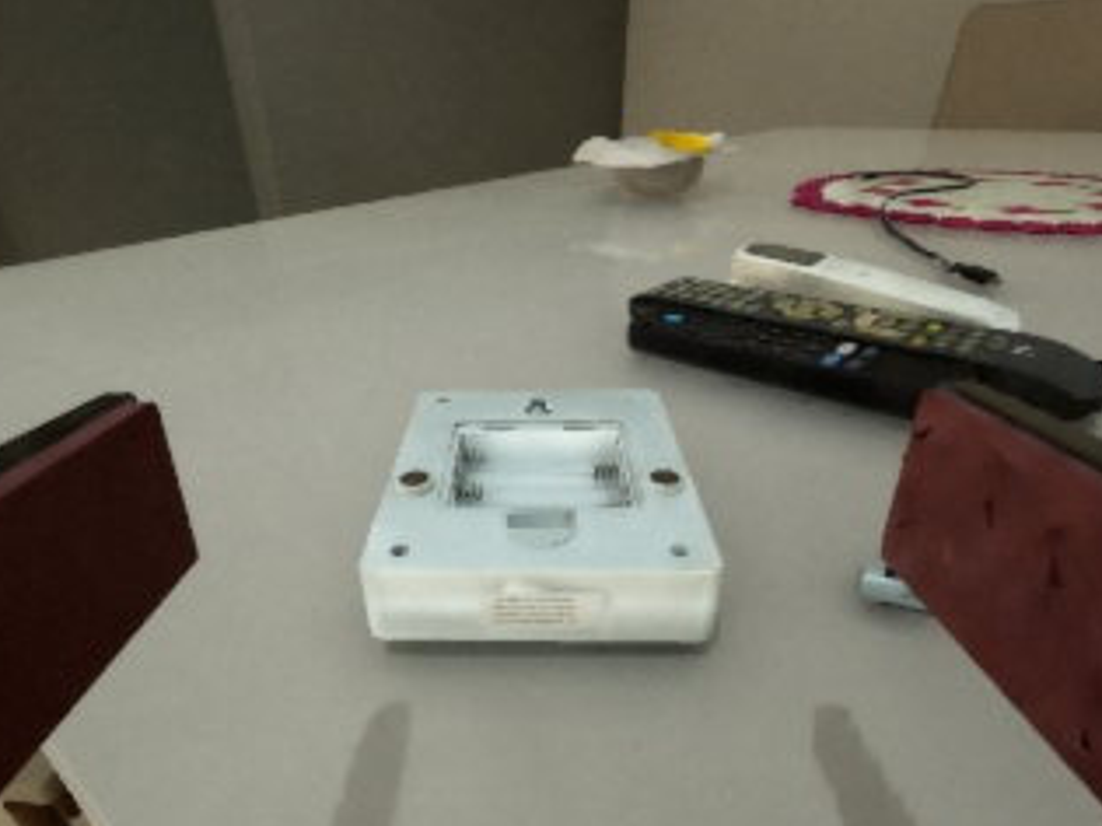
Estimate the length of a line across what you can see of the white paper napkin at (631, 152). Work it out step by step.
Actual size: about 16.1 cm
Edge pixels: (577, 152), (720, 152)
Apparent size = 720 - 577 = 143 px
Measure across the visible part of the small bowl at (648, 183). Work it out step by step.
Actual size: about 8.2 cm
Edge pixels: (619, 187), (699, 176)
Apparent size = sqrt((699 - 619)^2 + (187 - 176)^2) = 81 px
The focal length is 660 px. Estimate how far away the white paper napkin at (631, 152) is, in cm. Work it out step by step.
Depth = focal length * actual size / apparent size = 660 * 16.1 / 143 = 74.3 cm
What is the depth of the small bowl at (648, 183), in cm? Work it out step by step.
Depth = focal length * actual size / apparent size = 660 * 8.2 / 81 = 66.8 cm
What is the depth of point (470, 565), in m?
0.146
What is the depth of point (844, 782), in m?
0.131
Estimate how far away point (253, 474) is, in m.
0.240
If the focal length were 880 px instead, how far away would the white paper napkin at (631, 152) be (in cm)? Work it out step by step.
Depth = focal length * actual size / apparent size = 880 * 16.1 / 143 = 99.1 cm
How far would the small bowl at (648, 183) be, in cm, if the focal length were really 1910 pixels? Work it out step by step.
Depth = focal length * actual size / apparent size = 1910 * 8.2 / 81 = 193.4 cm
